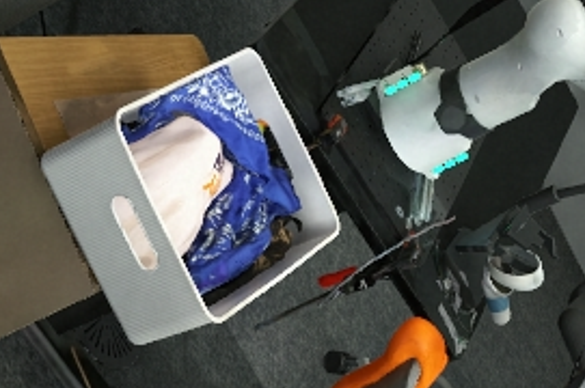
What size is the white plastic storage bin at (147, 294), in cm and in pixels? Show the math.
Physical span: about 29.8 cm
Opposite edges: (143, 97), (246, 303)
Apparent span = sqrt((246 - 143)^2 + (303 - 97)^2) = 230 px
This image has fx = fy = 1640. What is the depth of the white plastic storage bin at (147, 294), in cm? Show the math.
Distance from the camera = focal length * physical span / apparent span = 1640 * 29.8 / 230 = 212.5 cm
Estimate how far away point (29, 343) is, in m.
2.992
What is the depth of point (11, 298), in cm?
218.9
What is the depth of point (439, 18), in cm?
304.0
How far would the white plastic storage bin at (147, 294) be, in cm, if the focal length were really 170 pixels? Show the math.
Distance from the camera = focal length * physical span / apparent span = 170 * 29.8 / 230 = 22.0 cm
